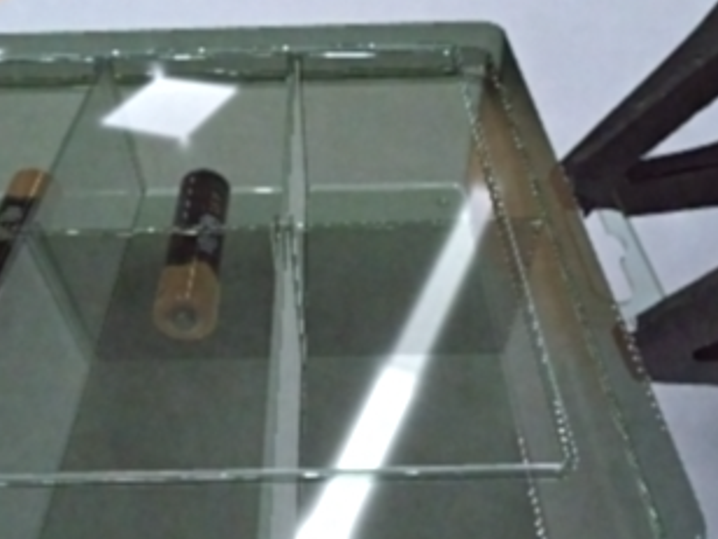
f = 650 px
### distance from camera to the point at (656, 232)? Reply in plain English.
The camera is separated from the point at (656, 232) by 8.7 inches.

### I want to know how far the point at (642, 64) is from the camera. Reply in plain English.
By my estimate, the point at (642, 64) is 11.6 inches from the camera.

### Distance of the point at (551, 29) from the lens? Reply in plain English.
Measured from the camera, the point at (551, 29) is 12.3 inches away.

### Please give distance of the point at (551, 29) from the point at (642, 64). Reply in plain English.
The point at (551, 29) and the point at (642, 64) are 1.7 inches apart.

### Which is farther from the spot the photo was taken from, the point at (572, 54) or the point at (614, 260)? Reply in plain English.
When the point at (572, 54) and the point at (614, 260) are compared by camera distance, the farther is the point at (572, 54).

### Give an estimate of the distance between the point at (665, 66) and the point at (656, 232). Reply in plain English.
The segment joining the point at (665, 66) and the point at (656, 232) has a length of 4.0 inches.

